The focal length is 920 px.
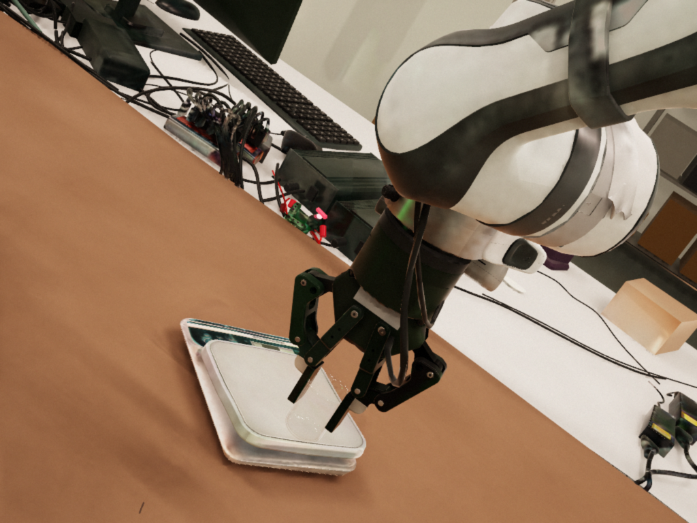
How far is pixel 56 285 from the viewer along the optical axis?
928 mm

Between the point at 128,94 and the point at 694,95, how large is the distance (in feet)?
3.929

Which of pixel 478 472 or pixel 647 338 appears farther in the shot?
pixel 647 338

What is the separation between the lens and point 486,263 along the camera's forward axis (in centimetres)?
73.9

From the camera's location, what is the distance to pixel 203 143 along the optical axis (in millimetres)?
1405

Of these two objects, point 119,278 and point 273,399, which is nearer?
point 273,399

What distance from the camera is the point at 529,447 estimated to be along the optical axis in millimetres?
1157

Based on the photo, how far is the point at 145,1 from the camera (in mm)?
1963

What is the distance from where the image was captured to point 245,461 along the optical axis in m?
0.830

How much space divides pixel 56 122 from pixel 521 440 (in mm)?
744

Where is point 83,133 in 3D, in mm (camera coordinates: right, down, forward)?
(-362, -174, 1255)

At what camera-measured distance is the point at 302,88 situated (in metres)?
2.023

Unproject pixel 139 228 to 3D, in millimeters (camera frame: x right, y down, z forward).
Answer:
(-253, -40, 1115)

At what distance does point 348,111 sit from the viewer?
206.3cm

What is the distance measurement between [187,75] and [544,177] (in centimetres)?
128.7

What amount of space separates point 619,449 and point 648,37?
994 mm

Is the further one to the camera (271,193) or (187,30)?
(187,30)
